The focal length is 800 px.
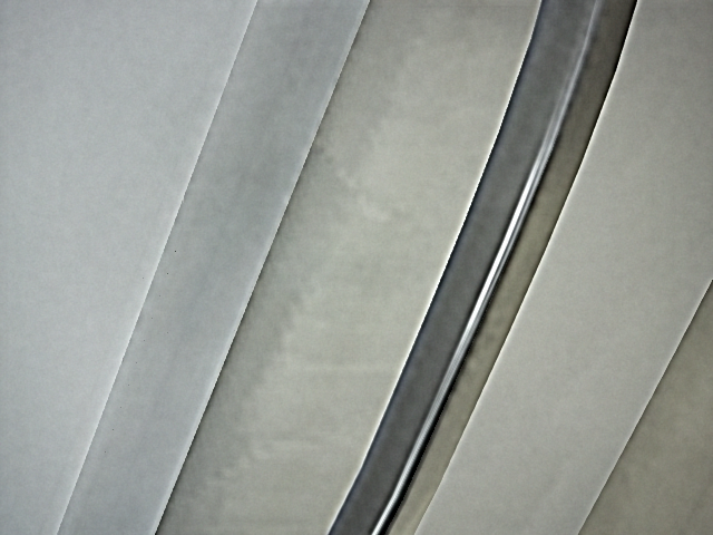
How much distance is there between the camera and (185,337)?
21.8cm

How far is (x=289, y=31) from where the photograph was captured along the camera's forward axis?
19.8 centimetres

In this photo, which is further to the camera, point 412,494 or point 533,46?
point 412,494

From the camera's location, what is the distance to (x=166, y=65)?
0.201 meters

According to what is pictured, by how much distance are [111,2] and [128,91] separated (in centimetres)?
2.7

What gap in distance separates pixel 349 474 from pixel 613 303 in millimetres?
293

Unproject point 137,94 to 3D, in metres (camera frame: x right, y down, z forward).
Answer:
(-0.056, -0.045, 0.207)

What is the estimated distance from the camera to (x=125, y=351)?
0.206 m

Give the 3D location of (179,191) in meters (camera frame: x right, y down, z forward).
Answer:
(-0.043, -0.019, 0.198)

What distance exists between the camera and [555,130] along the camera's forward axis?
0.237m

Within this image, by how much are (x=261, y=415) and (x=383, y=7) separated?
147 millimetres

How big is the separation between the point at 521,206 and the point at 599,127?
20.2 centimetres

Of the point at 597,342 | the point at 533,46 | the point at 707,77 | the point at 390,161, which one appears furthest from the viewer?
the point at 597,342

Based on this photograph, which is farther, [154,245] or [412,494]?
[412,494]

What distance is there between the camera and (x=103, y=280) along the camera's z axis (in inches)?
8.24

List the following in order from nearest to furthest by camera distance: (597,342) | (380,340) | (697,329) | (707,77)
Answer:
(380,340) < (707,77) < (597,342) < (697,329)

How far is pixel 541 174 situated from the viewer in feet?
0.784

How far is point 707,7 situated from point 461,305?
32.2 cm

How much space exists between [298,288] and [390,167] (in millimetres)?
54

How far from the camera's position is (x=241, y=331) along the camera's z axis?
0.855ft

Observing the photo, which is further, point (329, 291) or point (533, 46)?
point (329, 291)

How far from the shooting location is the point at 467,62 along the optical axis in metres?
0.295

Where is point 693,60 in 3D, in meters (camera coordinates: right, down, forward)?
(0.205, -0.126, 0.487)
